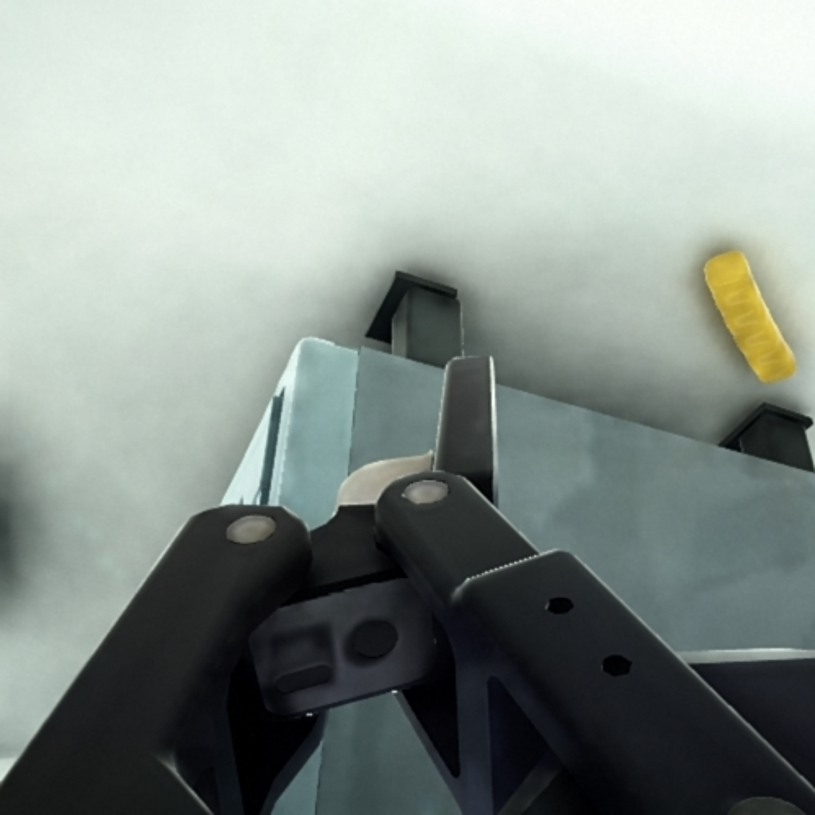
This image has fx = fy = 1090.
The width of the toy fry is 1.2 cm.
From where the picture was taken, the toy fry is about 32.3 cm away.
